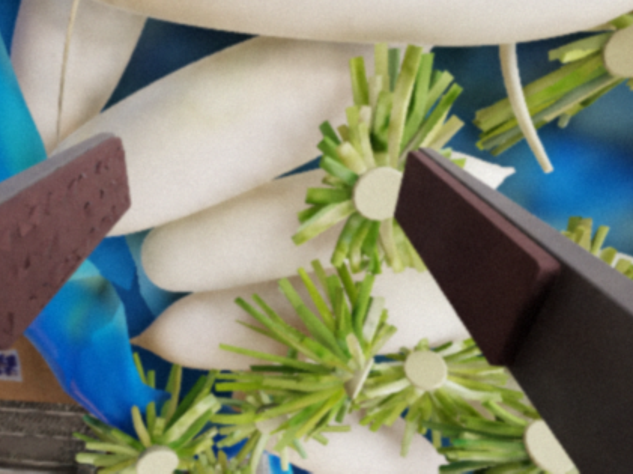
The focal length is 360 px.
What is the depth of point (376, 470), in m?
0.234
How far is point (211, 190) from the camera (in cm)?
18.0
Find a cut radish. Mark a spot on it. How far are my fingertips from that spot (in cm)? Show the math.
Where the fingertips would meet: at (266, 178), depth ≈ 9.8 cm
Cut radish: at (375, 130), depth ≈ 13.4 cm
Ahead = object depth - fingertip depth = 13.4 - 9.8 = 3.6 cm
Right of the fingertips ≈ 3.9 cm
Down from the fingertips ≈ -2.4 cm
Total distance = √(ahead² + right² + down²) = √(3.6² + 3.9² + (-2.4)²) = 5.8 cm
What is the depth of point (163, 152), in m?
0.165
